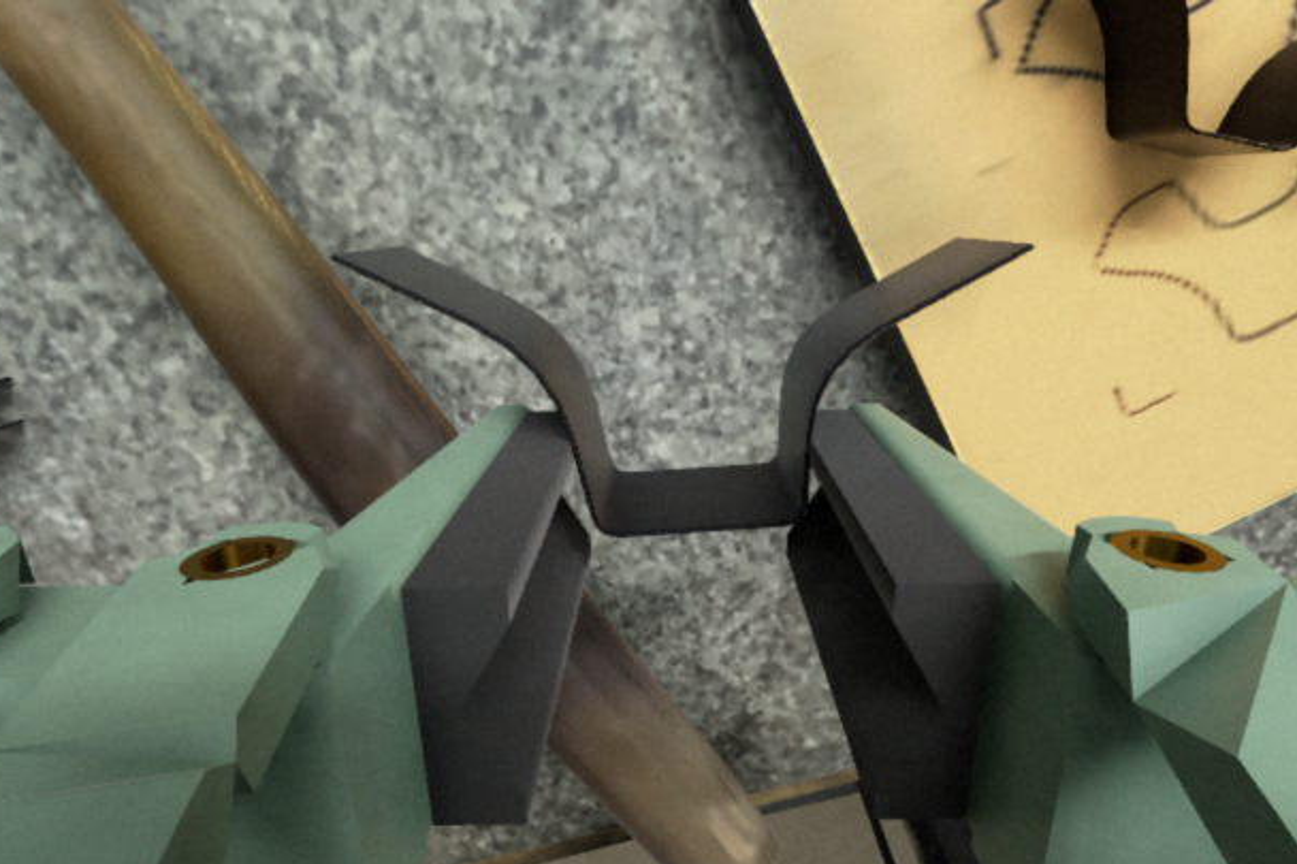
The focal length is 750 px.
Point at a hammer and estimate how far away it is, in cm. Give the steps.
Position in the image: (299, 374)
Opposite edges: (147, 261), (259, 175)
Apparent size = sqrt((259 - 147)^2 + (261 - 175)^2) = 141 px
True size: about 2.7 cm
Distance = focal length * true size / apparent size = 750 * 2.7 / 141 = 14.4 cm
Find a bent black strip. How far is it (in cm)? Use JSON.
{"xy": [833, 338], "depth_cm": 9.1}
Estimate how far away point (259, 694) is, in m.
0.033
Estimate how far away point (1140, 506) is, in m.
0.174
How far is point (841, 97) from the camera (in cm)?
14.1
